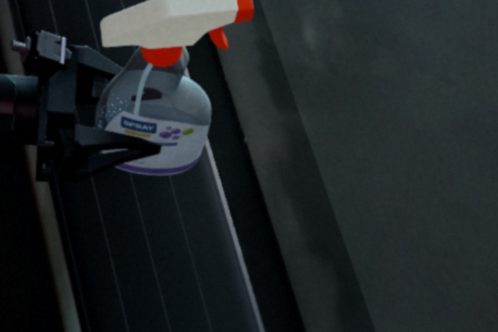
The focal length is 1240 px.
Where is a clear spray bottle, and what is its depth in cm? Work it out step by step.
Position in the image: (139, 107)
Opposite edges: (95, 110), (210, 110)
Span in pixels = 210 - 95 = 115 px
True span ≈ 9.5 cm
Distance from the camera = focal length * true span / span in pixels = 1240 * 9.5 / 115 = 102.4 cm
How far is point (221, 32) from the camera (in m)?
0.914
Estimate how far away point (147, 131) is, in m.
1.005
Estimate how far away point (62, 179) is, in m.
1.032
